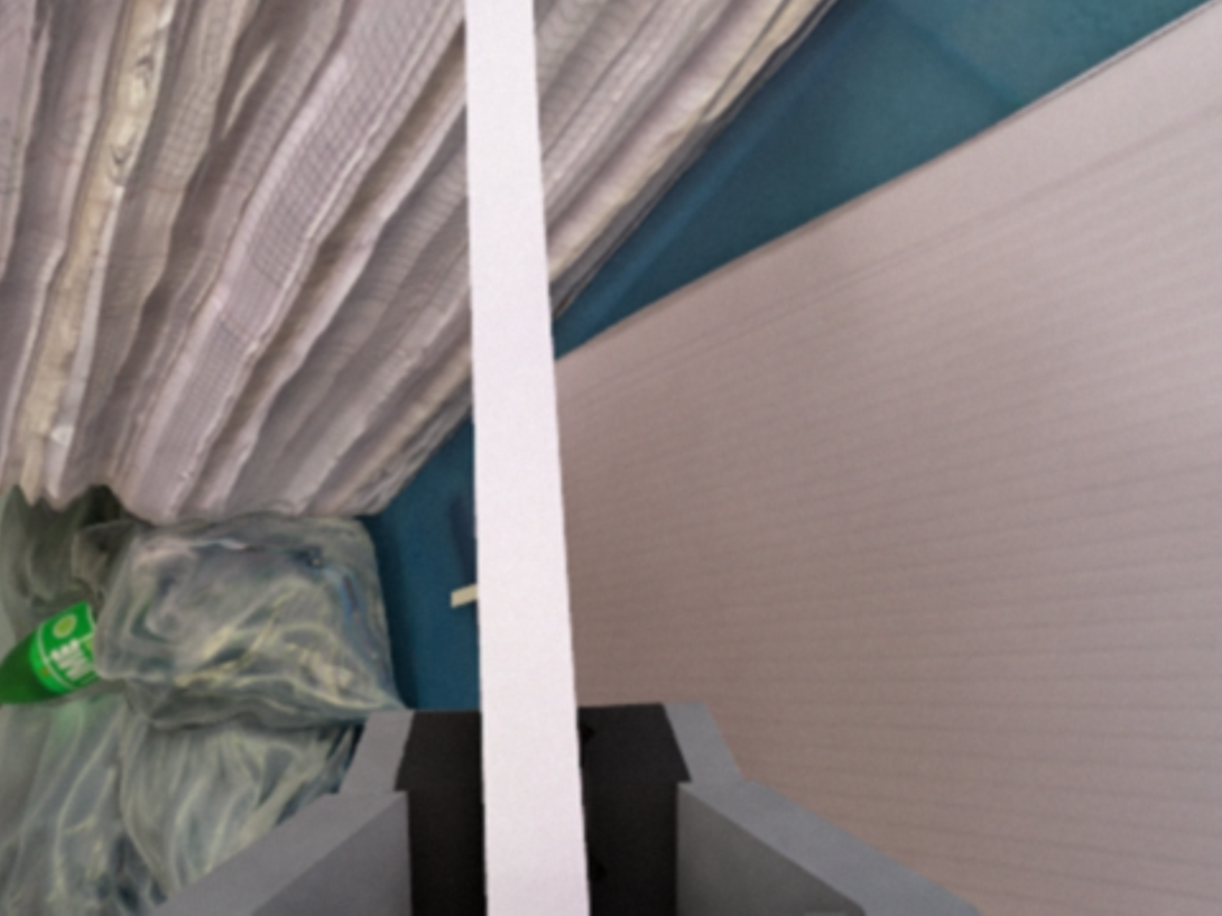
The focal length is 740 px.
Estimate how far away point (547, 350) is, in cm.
7.6
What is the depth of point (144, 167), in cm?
35.1
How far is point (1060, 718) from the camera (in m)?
0.217
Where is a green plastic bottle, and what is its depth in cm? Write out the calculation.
Location: (57, 651)
Edge pixels: (25, 635), (59, 696)
Span in pixels = √((59 - 25)² + (696 - 635)²) = 70 px
Real span ≈ 6.9 cm
Distance = focal length × real span / span in pixels = 740 × 6.9 / 70 = 72.9 cm
